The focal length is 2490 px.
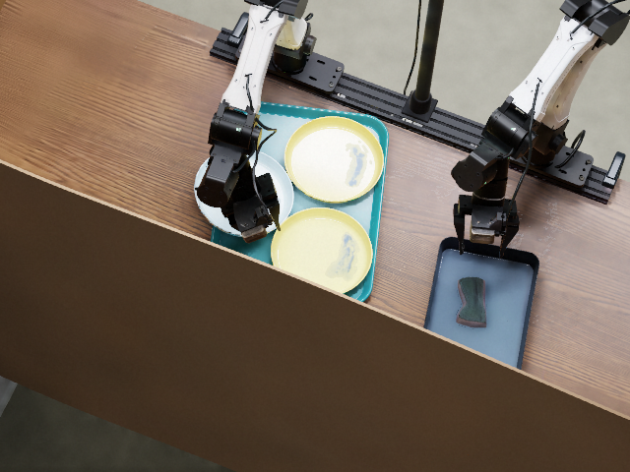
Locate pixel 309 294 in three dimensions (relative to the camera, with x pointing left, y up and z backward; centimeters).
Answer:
(0.8, -8.7, -368.9)

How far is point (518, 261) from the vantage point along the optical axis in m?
4.519

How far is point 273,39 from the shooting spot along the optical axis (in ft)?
13.897

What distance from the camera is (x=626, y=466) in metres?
3.704

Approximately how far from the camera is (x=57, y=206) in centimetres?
377.1

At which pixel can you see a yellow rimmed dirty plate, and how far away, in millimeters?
(328, 167), 4599 millimeters

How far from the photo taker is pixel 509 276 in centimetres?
450.6

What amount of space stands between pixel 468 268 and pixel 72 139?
0.772m

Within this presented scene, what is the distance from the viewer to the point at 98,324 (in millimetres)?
4067

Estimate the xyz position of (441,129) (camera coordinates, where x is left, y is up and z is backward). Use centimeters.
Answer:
(-23.6, 20.0, -464.3)

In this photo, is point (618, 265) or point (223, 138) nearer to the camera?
point (223, 138)

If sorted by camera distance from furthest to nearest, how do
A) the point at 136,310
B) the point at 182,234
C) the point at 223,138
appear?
the point at 223,138, the point at 136,310, the point at 182,234

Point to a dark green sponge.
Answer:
(476, 297)

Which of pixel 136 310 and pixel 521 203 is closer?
pixel 136 310

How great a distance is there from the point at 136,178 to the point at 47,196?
0.822 meters

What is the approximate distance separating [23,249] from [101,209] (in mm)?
273

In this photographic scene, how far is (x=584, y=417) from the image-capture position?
3634mm

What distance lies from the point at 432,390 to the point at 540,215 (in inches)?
34.78

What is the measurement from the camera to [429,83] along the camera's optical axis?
4.576 meters
